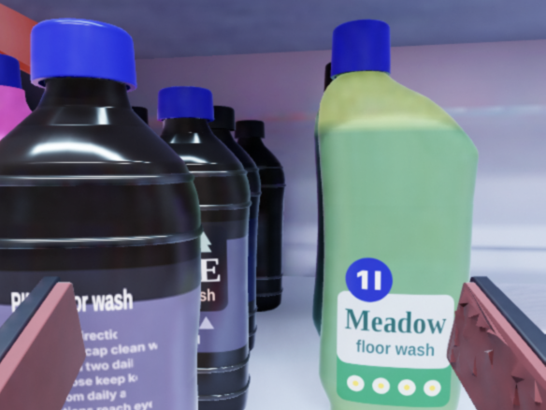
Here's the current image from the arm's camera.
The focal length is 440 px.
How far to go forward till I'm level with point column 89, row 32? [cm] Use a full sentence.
For the fingertips to be even with point column 89, row 32, the arm must advance 5.8 centimeters.
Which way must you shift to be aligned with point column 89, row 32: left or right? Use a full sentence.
To grasp point column 89, row 32, the jaws have to slide left.
